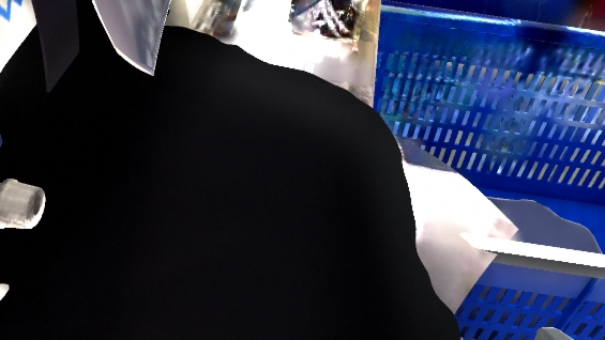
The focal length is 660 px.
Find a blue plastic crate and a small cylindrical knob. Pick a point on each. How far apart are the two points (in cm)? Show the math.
Blue plastic crate: pixel (585, 288), depth: about 83.1 cm
Small cylindrical knob: pixel (26, 206), depth: about 26.0 cm
Difference across the image: about 49.8 cm
Depth difference = 83.1 - 26.0 = 57.1 cm
Straight-line distance = sqrt(difference across the image^2 + depth difference^2) = sqrt(49.8^2 + 57.1^2) = 75.8 cm
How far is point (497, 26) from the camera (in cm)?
110.5
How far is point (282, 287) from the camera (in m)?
0.348
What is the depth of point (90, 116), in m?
0.395
